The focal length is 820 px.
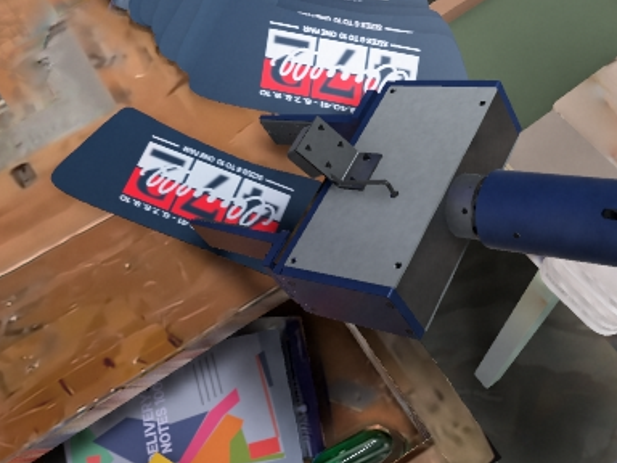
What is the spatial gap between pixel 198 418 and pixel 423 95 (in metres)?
0.295

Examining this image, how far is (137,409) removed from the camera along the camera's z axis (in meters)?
0.625

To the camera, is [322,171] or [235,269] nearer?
[322,171]

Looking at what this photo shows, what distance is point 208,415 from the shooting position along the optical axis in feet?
2.039

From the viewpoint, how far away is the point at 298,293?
0.478m

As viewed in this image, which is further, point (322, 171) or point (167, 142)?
point (167, 142)

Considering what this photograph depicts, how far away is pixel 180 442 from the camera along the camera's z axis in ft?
2.015

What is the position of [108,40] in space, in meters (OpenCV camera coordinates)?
(-0.160, -0.152, 0.657)

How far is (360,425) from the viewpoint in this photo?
63.5 centimetres

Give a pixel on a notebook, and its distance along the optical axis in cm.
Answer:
(293, 351), 64.4 cm

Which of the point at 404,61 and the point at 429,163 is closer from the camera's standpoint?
the point at 429,163

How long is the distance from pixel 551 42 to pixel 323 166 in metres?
0.673

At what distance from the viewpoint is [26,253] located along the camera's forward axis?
23.05 inches

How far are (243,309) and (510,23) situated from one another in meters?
0.667

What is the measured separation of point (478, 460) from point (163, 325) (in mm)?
244

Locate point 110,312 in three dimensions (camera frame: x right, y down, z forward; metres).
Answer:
(-0.135, 0.055, 0.566)

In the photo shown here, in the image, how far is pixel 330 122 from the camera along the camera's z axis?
21.56 inches

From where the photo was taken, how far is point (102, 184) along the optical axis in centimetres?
60.3
